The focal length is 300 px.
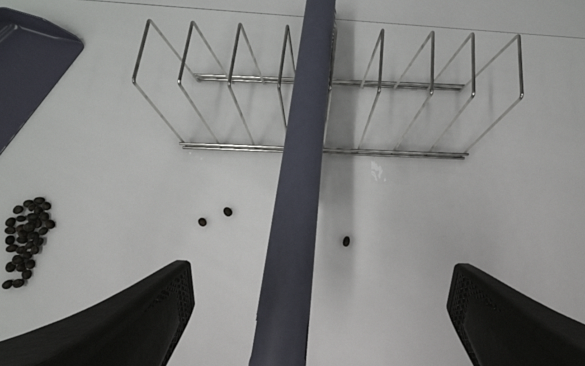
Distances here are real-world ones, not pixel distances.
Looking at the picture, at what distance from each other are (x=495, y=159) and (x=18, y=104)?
1.704 feet

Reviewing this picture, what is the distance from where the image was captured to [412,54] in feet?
1.14

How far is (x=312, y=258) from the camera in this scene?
17.0cm

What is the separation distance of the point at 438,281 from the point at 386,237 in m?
0.07

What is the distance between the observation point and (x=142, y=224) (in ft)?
1.04

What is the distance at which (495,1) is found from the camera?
360 mm

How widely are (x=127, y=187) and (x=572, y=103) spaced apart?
1.623 feet

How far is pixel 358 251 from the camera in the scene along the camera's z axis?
0.972 feet

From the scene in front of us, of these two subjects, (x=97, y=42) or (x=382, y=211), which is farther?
(x=97, y=42)

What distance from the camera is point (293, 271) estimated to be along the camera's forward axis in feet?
0.53

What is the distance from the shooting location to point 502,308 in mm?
80

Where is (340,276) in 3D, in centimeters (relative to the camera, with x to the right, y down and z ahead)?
(4.9, 9.2, 29.1)

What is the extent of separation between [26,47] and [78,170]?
6.47 inches

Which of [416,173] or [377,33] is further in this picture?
[377,33]

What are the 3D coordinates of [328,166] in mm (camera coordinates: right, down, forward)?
(39, -17, 320)

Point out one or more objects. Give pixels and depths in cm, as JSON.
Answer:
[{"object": "grey purple brush", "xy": [278, 338], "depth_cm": 14.7}, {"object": "silver wire rack", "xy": [473, 63], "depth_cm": 22.4}]

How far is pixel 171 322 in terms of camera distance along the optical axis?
0.331ft
